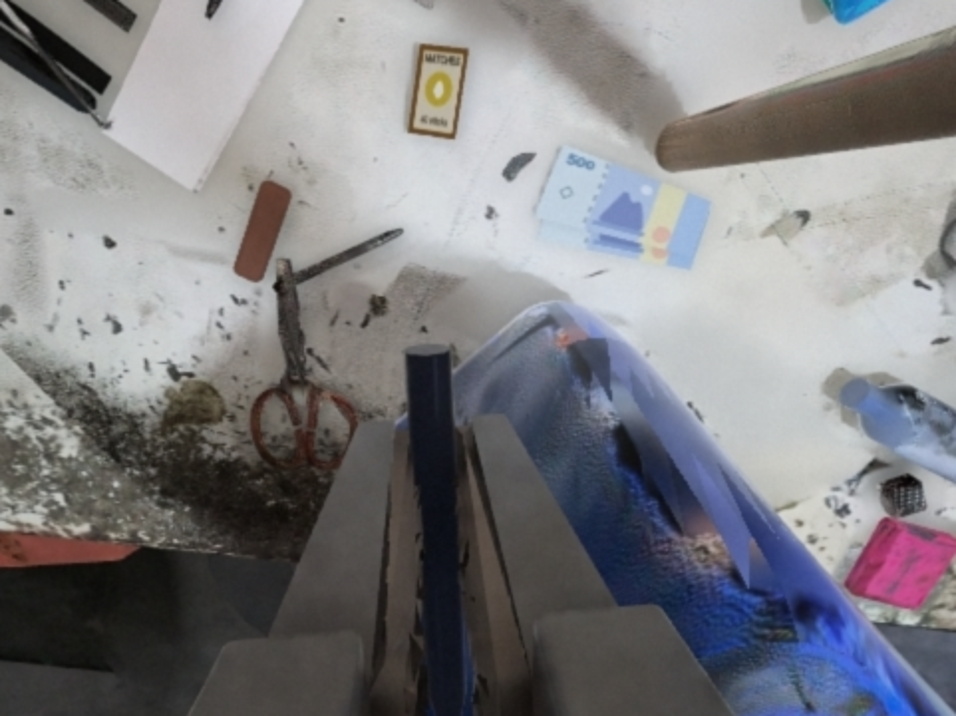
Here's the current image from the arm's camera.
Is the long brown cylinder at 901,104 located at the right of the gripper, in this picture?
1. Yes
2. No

1

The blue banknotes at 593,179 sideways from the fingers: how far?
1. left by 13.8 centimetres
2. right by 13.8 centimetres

2

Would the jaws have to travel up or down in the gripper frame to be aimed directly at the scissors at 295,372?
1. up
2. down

2

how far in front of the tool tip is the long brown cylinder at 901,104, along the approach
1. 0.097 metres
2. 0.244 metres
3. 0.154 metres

3

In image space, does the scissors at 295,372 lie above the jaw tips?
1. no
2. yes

2

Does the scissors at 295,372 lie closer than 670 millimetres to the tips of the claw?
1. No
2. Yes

2

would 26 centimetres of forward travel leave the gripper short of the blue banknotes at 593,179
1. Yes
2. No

1

